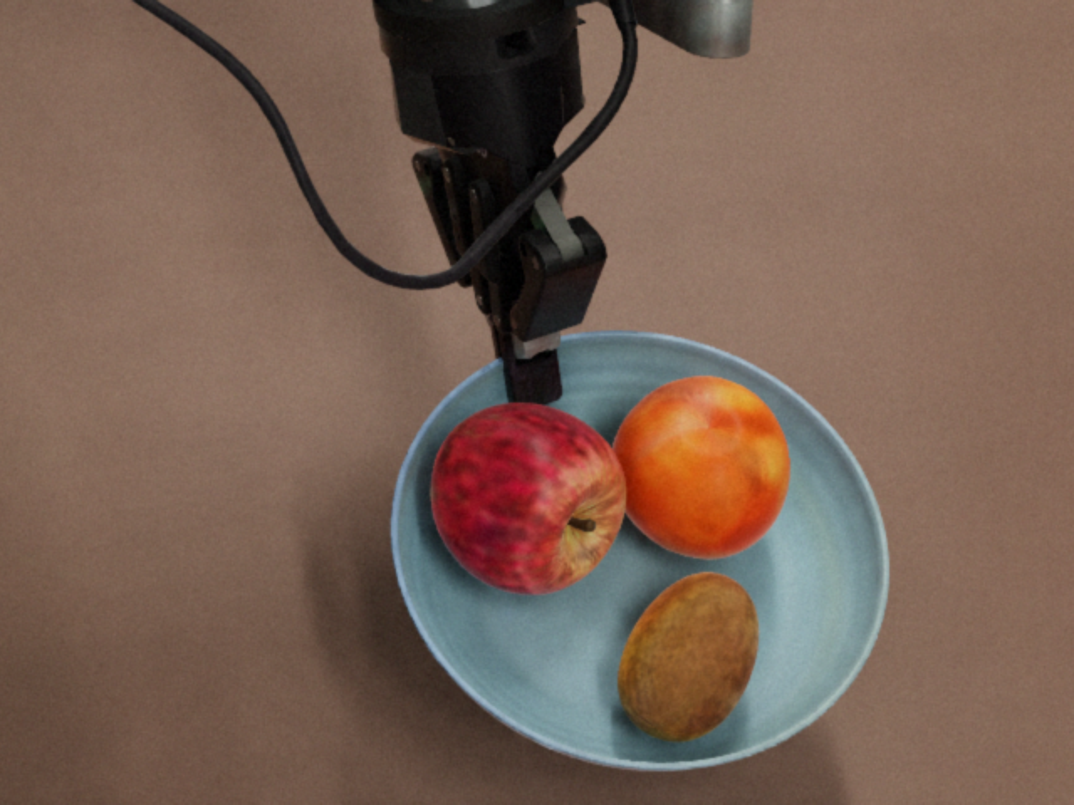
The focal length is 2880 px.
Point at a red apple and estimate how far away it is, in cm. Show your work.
Pixel: (521, 462)
Endpoints: (431, 498), (625, 498)
Size in the image = 625 − 431 = 194 px
Actual size ≈ 7.5 cm
Depth = focal length × actual size / size in the image = 2880 × 7.5 / 194 = 111.3 cm
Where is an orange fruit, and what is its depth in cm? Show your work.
Pixel: (690, 472)
Endpoints: (686, 377), (721, 558)
Size in the image = √((721 − 686)² + (558 − 377)²) = 184 px
Actual size ≈ 7.2 cm
Depth = focal length × actual size / size in the image = 2880 × 7.2 / 184 = 112.7 cm
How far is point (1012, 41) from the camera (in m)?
1.478
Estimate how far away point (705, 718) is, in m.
1.081
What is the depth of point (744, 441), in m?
1.107
